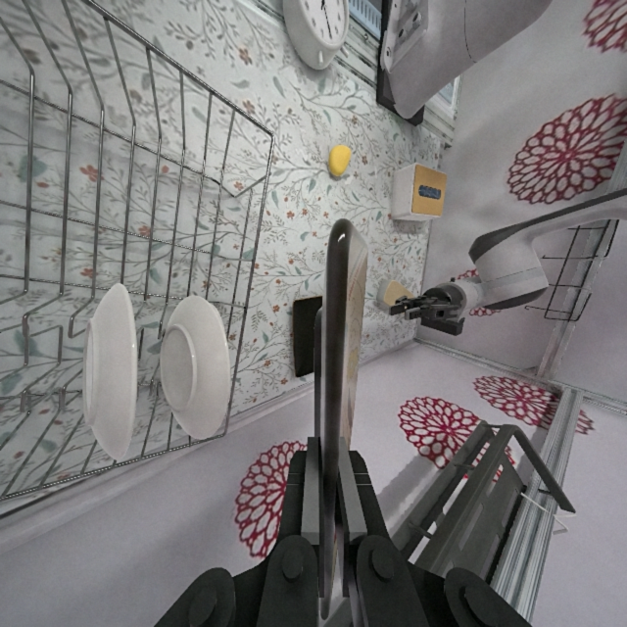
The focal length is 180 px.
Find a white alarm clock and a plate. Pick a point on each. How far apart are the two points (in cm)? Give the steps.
White alarm clock: pixel (313, 26), depth ≈ 29.3 cm
Plate: pixel (100, 397), depth ≈ 16.7 cm
Offset across the image ≈ 57.2 cm
Depth offset = 29.3 - 16.7 = 12.6 cm
Distance = √(offset across the image² + depth offset²) = √(57.2² + 12.6²) = 58.6 cm
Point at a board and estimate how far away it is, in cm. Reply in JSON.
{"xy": [338, 377], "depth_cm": 5.2}
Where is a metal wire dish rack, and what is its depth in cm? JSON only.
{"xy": [28, 189], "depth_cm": 19.5}
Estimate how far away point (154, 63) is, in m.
0.24
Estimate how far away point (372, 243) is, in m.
0.53
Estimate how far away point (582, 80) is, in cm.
42.4
